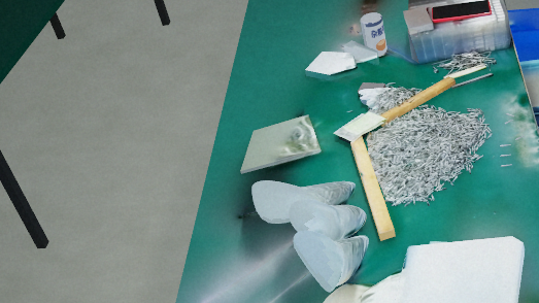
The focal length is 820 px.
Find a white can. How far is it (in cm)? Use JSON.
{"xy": [379, 42], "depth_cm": 251.1}
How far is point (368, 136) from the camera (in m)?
2.20
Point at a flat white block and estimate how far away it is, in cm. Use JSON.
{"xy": [345, 67], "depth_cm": 249.1}
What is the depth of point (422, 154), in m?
2.10
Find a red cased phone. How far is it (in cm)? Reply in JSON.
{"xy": [462, 9], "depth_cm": 240.0}
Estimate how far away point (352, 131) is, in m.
2.23
